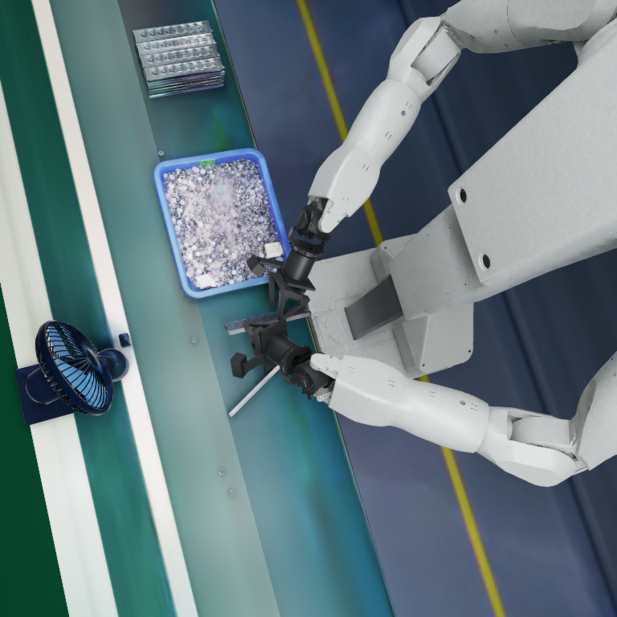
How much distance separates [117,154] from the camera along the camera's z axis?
1235 mm

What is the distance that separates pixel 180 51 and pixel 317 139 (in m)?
1.064

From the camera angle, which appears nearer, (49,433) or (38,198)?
(49,433)

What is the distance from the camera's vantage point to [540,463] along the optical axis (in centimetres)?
88.2

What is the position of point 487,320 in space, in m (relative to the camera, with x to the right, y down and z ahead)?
(0.770, 0.054, 2.233)

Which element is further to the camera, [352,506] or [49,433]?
[352,506]

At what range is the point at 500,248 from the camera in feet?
2.685

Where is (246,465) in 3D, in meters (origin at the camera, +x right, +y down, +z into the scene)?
(-0.138, 0.348, 1.147)

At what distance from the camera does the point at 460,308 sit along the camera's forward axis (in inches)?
67.28

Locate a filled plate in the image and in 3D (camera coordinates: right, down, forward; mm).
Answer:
[185,28], at (-299, -682, 1262)

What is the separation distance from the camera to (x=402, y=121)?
3.348 ft

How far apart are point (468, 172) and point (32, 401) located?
3.139 feet

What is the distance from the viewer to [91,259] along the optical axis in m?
1.172

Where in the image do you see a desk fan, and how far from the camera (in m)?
[53,396], 0.971 m

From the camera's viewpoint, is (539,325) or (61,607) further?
(539,325)

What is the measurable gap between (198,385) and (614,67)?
94.1cm

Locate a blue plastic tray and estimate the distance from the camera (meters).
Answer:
(193, 292), 1.171 meters

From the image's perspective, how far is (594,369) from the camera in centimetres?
229.3

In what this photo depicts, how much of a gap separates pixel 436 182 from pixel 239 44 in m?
1.060

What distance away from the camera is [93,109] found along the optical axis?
124.6cm
